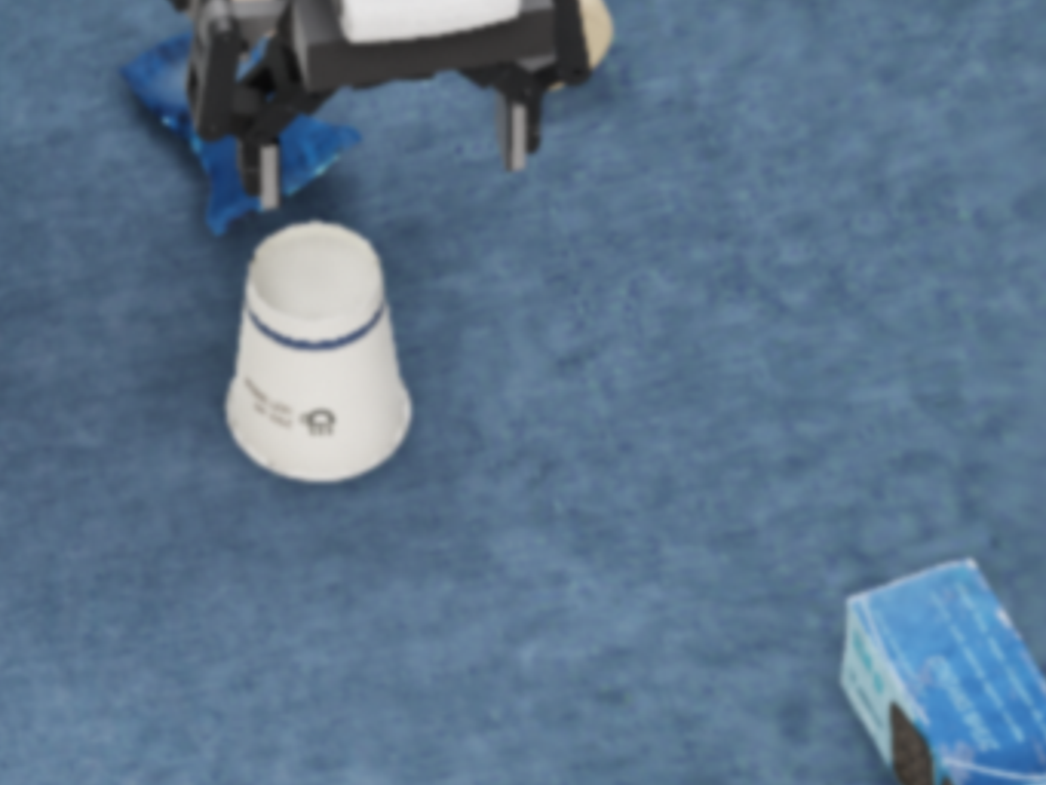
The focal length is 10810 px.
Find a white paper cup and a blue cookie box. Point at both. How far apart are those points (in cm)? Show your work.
White paper cup: at (296, 335), depth: about 429.7 cm
Blue cookie box: at (937, 694), depth: about 420.8 cm
Difference in the image plane: about 28.6 cm
Depth difference = 429.7 - 420.8 = 8.9 cm
Straight-line distance = sqrt(difference in the image plane^2 + depth difference^2) = sqrt(28.6^2 + 8.9^2) = 30.0 cm
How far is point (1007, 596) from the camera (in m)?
4.306
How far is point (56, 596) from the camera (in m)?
4.309
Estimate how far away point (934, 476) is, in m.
4.348
